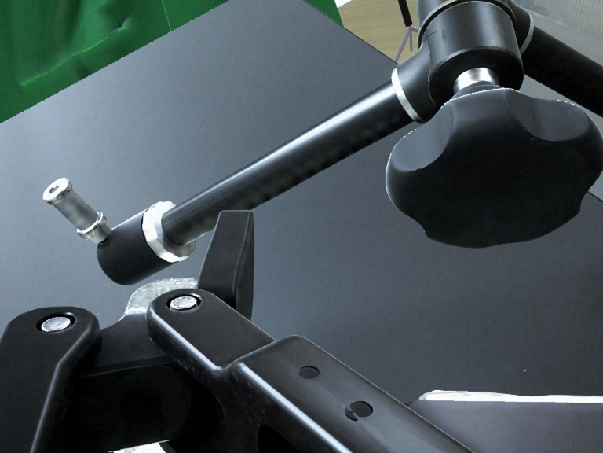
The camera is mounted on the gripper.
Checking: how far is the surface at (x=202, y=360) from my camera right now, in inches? Roughly 3.9 in from the viewpoint.
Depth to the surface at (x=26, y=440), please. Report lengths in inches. 3.3 in.
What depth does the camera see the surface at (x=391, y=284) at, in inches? It's roughly 20.3 in from the lens.
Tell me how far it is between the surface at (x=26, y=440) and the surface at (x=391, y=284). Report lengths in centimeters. Roughly 44.2 cm.
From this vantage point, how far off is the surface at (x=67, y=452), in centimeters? Maybe 10.8 cm.
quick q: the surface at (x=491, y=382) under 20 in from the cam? yes
